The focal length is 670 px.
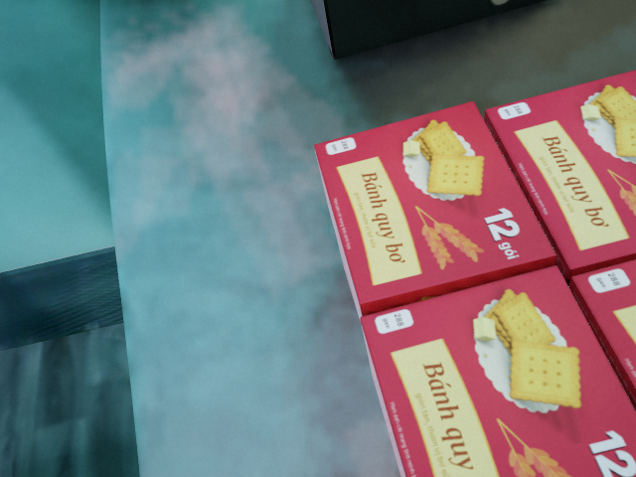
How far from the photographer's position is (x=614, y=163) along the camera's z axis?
1.064ft

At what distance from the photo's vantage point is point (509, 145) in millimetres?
342

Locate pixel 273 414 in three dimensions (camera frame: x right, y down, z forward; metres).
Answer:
(-0.027, 0.106, 0.402)

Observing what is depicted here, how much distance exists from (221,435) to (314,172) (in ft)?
0.698

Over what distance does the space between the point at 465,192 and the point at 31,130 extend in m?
0.885

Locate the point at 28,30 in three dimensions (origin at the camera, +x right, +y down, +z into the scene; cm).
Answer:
(-39.1, -28.1, 90.3)

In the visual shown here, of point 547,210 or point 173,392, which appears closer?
point 547,210

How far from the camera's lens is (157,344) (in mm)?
444

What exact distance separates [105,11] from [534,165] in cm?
53.6

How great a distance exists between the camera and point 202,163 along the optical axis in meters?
0.541

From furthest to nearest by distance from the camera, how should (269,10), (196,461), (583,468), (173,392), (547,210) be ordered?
(269,10) > (173,392) > (196,461) > (547,210) > (583,468)

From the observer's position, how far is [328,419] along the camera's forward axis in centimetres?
39.4

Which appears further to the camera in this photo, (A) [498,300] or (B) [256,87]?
(B) [256,87]

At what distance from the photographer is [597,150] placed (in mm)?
331

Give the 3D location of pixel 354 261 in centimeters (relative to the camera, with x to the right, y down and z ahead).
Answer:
(1.7, 1.1, 31.1)

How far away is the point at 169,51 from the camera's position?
641 mm

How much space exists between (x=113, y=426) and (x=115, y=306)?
24.7cm

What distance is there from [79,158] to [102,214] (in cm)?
14.0

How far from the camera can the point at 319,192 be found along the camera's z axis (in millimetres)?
503

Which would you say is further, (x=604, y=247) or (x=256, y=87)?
(x=256, y=87)

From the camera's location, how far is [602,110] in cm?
34.6

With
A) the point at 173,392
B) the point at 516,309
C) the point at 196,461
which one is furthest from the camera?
the point at 173,392

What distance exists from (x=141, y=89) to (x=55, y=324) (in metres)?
0.958
